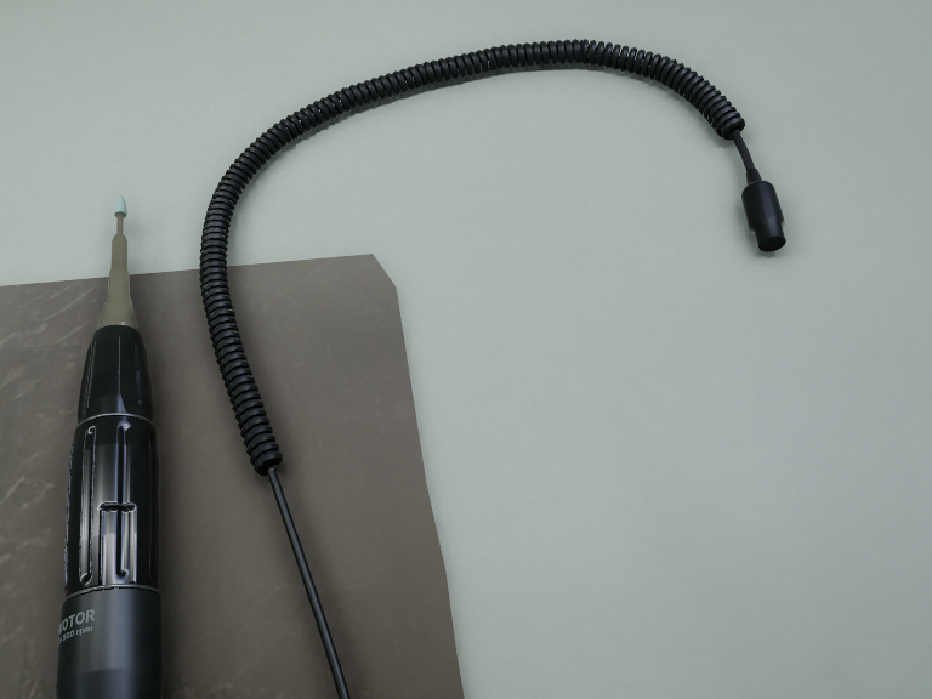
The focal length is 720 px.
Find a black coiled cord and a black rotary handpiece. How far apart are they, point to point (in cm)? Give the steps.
Black coiled cord: pixel (261, 151), depth ≈ 30.6 cm
Black rotary handpiece: pixel (114, 477), depth ≈ 21.1 cm
Offset in the image plane ≈ 12.5 cm
Depth offset = 30.6 - 21.1 = 9.5 cm
Distance = sqrt(offset in the image plane^2 + depth offset^2) = sqrt(12.5^2 + 9.5^2) = 15.7 cm
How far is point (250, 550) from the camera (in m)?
0.22
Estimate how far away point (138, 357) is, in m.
0.24
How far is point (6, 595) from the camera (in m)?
0.22
